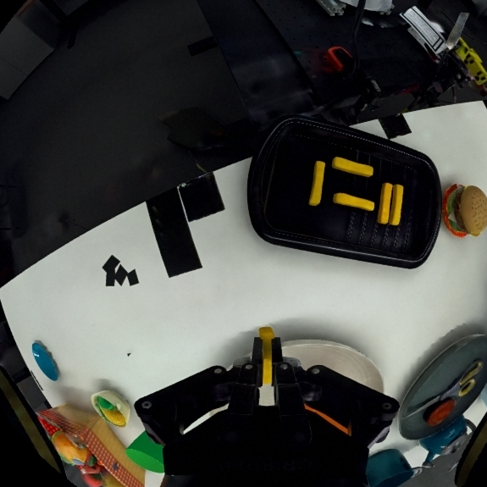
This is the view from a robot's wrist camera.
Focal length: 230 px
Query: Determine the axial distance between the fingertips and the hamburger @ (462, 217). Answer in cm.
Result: ~6.7 centimetres
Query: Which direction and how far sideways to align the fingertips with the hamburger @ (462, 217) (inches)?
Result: right 10.3 inches
